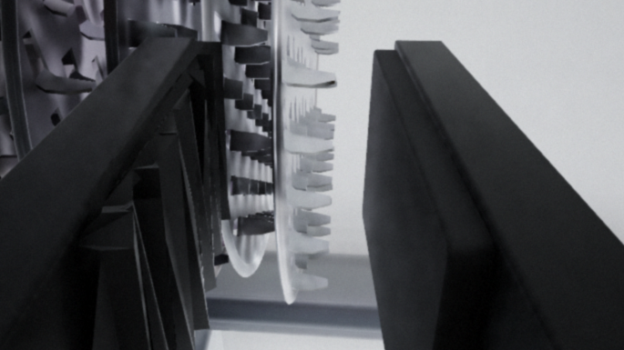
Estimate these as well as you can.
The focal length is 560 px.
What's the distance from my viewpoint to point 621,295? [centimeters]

3.1 centimeters.

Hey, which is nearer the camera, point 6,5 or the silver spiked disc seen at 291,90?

Point 6,5.

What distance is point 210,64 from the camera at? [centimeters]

6.9 centimeters.

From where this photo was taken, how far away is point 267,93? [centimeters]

13.7 centimeters.

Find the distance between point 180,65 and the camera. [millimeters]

64 millimeters.

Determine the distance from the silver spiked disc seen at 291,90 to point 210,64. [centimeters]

2.1 centimeters.

